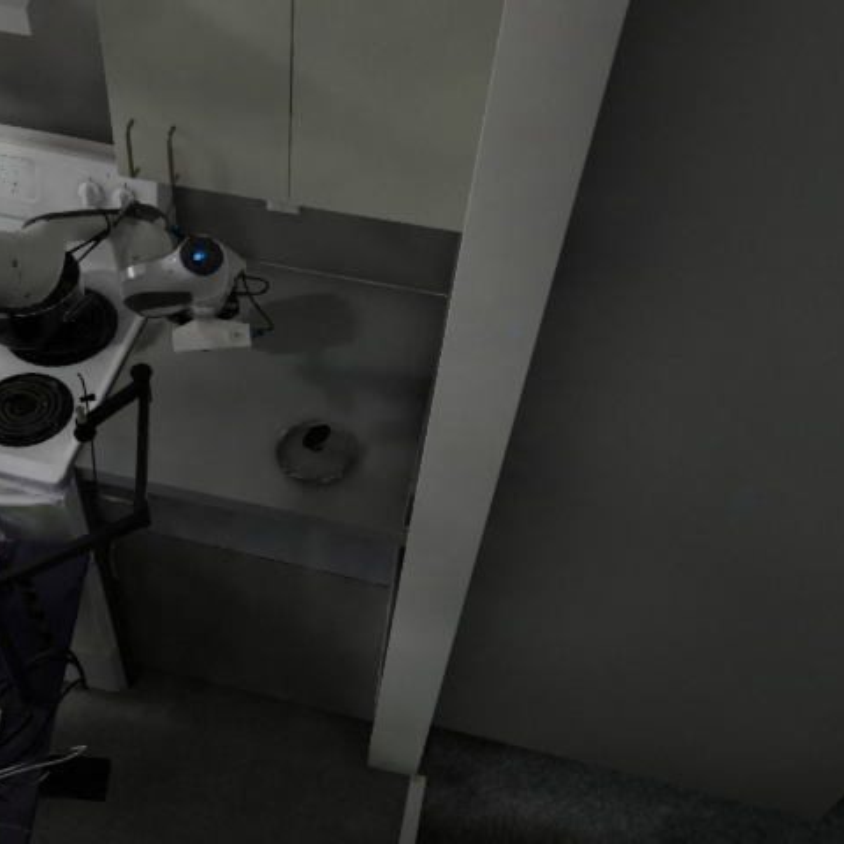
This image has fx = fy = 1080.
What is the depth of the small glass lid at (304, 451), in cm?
203.8
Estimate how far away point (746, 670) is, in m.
2.135
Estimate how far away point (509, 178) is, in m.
1.254
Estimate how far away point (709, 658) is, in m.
2.136
